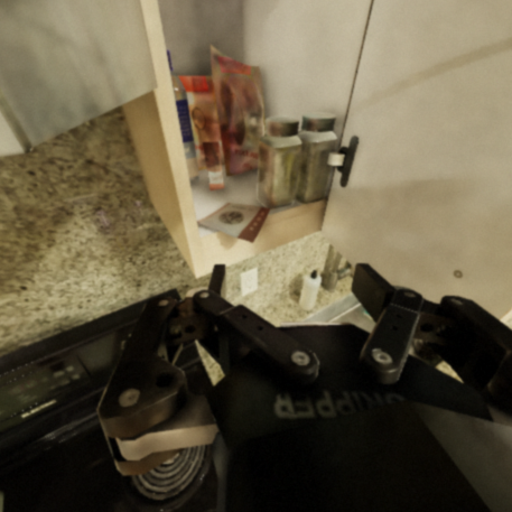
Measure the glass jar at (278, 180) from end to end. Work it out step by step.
Actual size ≈ 9.6 cm
Edge pixels: (277, 208), (281, 136)
Size in pixels = √((281 − 277)² + (208 − 136)²) = 72 px
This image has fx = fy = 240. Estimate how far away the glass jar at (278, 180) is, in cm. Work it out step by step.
Distance = focal length × actual size ÷ size in pixels = 240 × 9.6 ÷ 72 = 32.0 cm
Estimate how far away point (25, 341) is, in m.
0.564
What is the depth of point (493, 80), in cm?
16.8
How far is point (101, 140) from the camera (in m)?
0.421
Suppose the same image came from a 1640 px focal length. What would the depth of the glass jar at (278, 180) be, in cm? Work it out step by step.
Distance = focal length × actual size ÷ size in pixels = 1640 × 9.6 ÷ 72 = 218.7 cm
